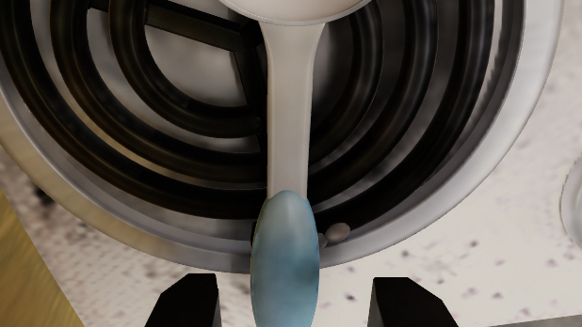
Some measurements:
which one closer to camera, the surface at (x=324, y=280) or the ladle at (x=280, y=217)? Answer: Closer: the ladle at (x=280, y=217)
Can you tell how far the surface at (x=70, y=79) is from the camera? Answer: Around 11.6 centimeters.
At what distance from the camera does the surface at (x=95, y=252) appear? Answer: It's about 16.6 centimeters away.
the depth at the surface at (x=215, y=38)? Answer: 11.8 centimeters or so.
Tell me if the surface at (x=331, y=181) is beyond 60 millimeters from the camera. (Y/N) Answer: Y.
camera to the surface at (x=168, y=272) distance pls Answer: About 17.0 centimeters.
